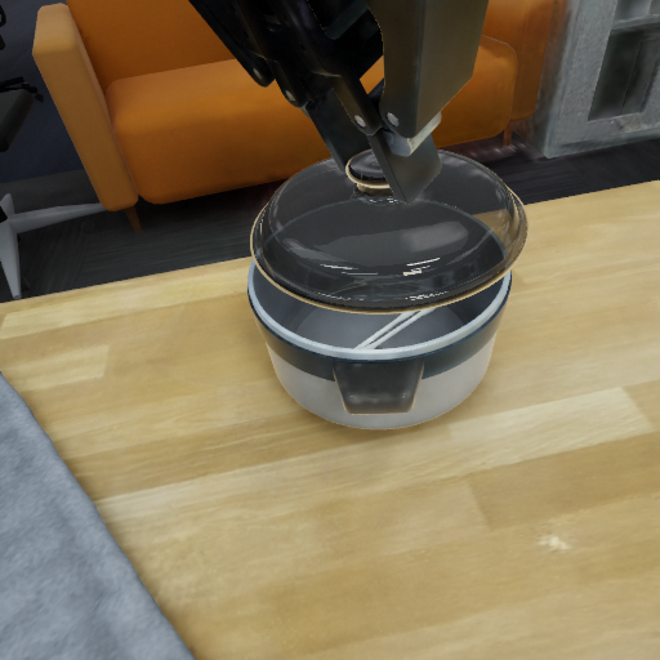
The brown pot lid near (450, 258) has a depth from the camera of 18.3 cm.
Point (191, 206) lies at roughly 197.4 cm from the camera.
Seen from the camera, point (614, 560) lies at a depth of 18.7 cm.
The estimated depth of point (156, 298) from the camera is 33.4 cm.
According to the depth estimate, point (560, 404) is 24.0 cm from the camera.
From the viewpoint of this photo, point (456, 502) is 21.0 cm away.
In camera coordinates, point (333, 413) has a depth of 23.1 cm.
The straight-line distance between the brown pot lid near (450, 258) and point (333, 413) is 9.2 cm.
